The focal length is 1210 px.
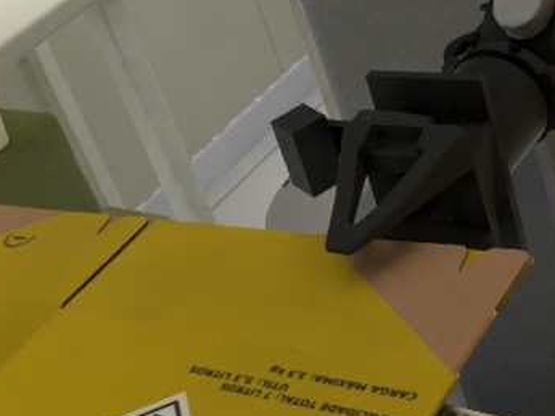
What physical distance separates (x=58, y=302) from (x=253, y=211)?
145.5cm

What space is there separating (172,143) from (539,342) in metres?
0.45

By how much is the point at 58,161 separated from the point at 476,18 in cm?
84.0

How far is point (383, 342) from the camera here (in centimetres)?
50.5

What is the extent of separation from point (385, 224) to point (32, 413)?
18.0 cm

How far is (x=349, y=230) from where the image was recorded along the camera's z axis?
0.55m

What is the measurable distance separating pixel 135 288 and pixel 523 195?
44.2 centimetres

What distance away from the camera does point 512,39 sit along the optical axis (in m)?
0.67

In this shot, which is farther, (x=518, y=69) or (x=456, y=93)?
(x=518, y=69)

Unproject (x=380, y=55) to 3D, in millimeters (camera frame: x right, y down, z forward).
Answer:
(74, -110, 875)

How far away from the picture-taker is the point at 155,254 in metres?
0.63

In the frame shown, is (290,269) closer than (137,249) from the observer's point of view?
Yes

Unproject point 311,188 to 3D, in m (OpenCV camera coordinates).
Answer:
(0.018, -0.011, 0.664)

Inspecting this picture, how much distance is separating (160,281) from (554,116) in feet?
0.73

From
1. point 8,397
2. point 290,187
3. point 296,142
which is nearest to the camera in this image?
point 8,397

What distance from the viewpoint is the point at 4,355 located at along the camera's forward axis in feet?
1.94

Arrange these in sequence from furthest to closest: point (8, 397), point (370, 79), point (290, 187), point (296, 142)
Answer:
point (290, 187) > point (296, 142) > point (370, 79) > point (8, 397)

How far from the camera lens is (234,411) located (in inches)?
19.62

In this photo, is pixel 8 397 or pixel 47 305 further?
pixel 47 305

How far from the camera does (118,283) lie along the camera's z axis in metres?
0.61

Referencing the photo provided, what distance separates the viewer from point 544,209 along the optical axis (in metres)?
0.96

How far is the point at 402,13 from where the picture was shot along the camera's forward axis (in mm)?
857

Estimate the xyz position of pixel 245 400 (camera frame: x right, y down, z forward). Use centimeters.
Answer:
(-1.3, 8.0, 50.2)
